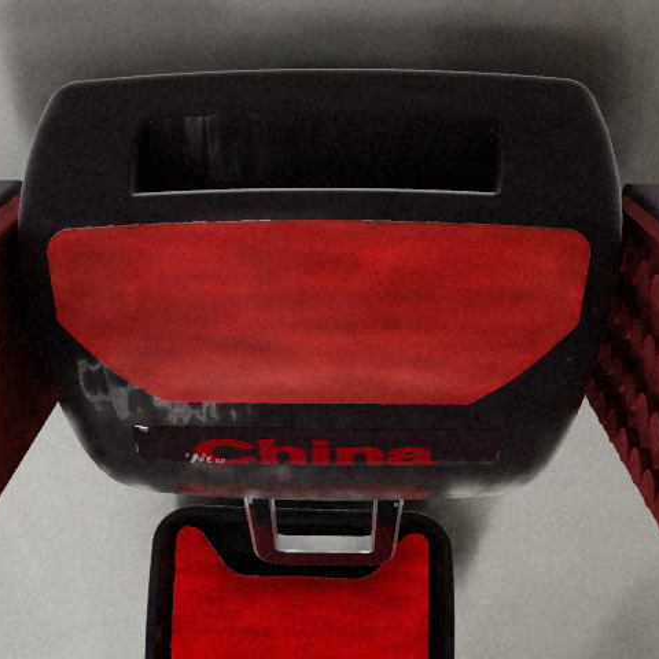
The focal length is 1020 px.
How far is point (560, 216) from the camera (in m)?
0.08
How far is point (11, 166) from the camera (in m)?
0.11
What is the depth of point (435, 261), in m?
0.08
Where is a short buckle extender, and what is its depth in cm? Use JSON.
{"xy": [234, 321], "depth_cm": 8.3}
